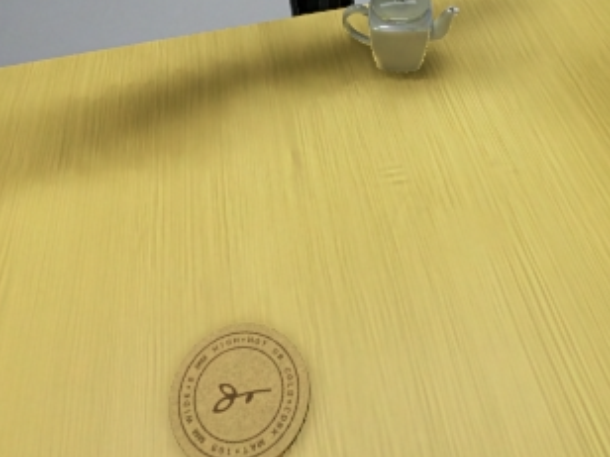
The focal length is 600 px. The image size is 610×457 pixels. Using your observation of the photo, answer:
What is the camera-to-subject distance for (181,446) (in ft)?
1.448

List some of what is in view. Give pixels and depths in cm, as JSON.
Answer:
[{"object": "brown cork coaster", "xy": [260, 412], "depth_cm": 44.6}]

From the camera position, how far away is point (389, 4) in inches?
21.51

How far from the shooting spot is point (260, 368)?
18.14 inches

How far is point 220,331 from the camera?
478 mm

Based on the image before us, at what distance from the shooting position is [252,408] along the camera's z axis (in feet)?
1.470
